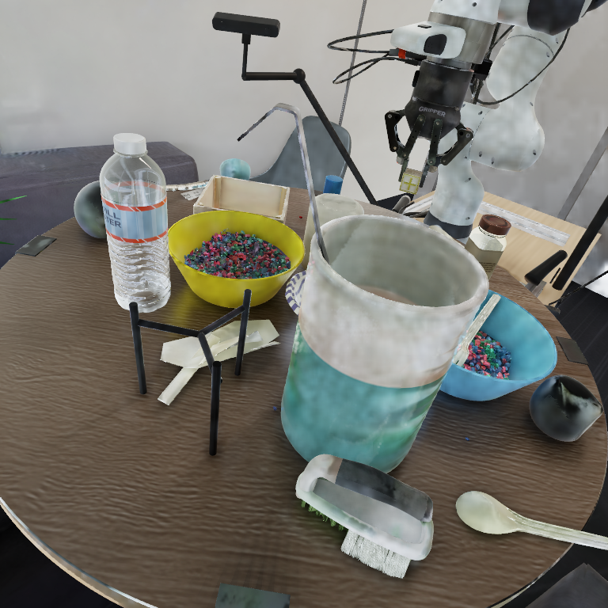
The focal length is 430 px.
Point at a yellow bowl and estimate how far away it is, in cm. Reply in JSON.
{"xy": [215, 249], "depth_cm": 59.7}
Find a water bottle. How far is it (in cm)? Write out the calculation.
Pixel: (128, 221)
Edge pixels: (106, 231), (167, 228)
Apparent span = sqrt((167 - 106)**2 + (231 - 228)**2) = 61 px
Real span ~ 6.2 cm
Depth = focal length * real span / apparent span = 430 * 6.2 / 61 = 43.7 cm
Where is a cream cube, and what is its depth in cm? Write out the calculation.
Pixel: (408, 183)
Edge pixels: (408, 193), (413, 169)
Apparent span = sqrt((413 - 408)**2 + (193 - 169)**2) = 25 px
Real span ~ 4.0 cm
Depth = focal length * real span / apparent span = 430 * 4.0 / 25 = 68.8 cm
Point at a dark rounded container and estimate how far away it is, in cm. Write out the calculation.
Pixel: (561, 410)
Edge pixels: (540, 430), (584, 385)
Apparent span = sqrt((584 - 540)**2 + (430 - 385)**2) = 63 px
Real span ~ 6.7 cm
Depth = focal length * real span / apparent span = 430 * 6.7 / 63 = 45.7 cm
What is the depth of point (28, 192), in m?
1.384
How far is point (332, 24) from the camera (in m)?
2.144
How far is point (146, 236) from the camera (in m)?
0.443
